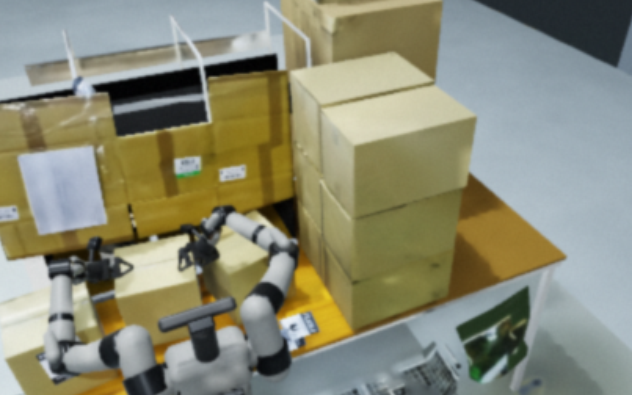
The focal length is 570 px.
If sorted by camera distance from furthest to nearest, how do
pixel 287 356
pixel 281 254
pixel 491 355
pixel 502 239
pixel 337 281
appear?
1. pixel 491 355
2. pixel 502 239
3. pixel 337 281
4. pixel 281 254
5. pixel 287 356

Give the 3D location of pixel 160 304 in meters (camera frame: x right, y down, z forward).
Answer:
(-0.509, 0.353, 1.887)

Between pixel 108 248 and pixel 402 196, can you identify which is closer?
pixel 402 196

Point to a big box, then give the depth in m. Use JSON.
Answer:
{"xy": [334, 88], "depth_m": 1.808}

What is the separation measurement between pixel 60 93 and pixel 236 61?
0.642 metres

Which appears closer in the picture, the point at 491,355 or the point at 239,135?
the point at 239,135

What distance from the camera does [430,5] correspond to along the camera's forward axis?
2.011 meters

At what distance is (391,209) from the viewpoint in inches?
68.35

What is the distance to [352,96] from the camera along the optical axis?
1759 millimetres

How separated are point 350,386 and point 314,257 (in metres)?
0.861

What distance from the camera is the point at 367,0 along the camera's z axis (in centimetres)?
203.2

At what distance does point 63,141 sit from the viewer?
1766 mm

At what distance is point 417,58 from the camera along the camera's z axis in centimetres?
211.2

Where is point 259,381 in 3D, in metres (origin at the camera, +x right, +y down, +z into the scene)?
(-0.276, 0.901, 2.773)

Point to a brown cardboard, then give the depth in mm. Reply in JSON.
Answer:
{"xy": [35, 173], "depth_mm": 1784}

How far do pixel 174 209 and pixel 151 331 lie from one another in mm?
428

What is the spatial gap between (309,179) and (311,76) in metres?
0.359

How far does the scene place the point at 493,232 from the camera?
2.411 meters

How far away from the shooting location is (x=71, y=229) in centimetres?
193.3
